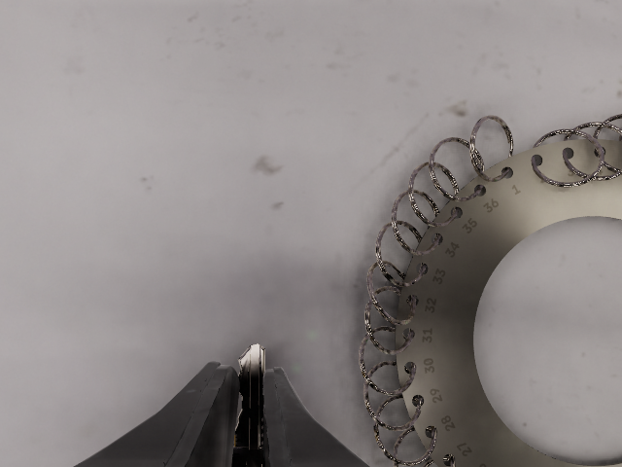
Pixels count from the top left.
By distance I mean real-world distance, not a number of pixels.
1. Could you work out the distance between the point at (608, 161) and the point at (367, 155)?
3.3 inches.
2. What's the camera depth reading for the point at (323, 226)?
7.3 inches.
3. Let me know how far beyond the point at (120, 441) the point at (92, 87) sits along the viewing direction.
3.6 inches.
